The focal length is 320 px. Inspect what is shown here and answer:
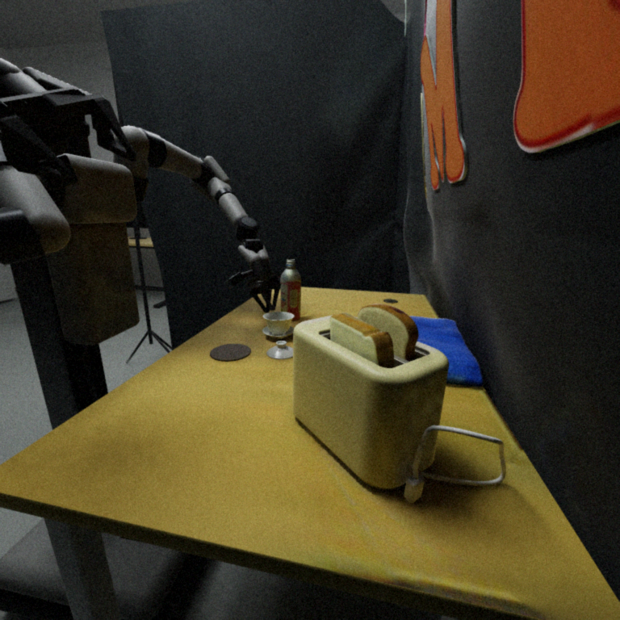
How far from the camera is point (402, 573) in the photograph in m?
0.31

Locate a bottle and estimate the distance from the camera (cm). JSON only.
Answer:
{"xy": [294, 291], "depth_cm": 99.6}

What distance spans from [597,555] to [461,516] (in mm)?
149

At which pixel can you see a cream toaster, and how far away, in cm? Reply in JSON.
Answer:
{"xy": [365, 431], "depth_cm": 38.9}

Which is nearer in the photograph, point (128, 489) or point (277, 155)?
point (128, 489)

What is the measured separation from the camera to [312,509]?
379 millimetres

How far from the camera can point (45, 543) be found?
2.868 ft

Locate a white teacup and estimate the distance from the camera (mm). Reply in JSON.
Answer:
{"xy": [278, 328], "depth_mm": 865}

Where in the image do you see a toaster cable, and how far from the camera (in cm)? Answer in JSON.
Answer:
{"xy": [411, 484], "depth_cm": 38.0}

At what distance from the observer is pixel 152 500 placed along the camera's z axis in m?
0.39

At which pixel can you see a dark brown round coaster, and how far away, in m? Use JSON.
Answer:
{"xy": [220, 351], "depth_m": 0.787}

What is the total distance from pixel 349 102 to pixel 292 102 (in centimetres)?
27.6

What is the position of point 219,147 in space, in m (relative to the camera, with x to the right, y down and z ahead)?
(-0.479, -0.859, 1.674)

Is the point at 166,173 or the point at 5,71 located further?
the point at 166,173

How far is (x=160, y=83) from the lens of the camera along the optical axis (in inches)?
64.62

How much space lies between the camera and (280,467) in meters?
0.44

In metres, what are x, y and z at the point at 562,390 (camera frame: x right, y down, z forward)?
(0.309, 0.098, 0.389)

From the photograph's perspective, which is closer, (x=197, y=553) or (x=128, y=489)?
(x=197, y=553)

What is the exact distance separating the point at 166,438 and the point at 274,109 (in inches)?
63.25

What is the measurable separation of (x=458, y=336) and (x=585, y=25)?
2.356ft

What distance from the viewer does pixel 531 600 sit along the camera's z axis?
294mm

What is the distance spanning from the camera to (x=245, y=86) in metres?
1.57
